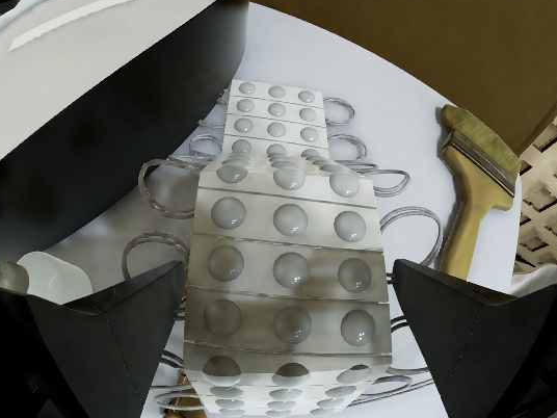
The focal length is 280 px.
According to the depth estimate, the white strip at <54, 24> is 24.9 centimeters from the camera.
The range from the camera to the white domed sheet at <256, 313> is 9.6 centimeters.
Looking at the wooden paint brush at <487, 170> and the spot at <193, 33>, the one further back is the wooden paint brush at <487, 170>.
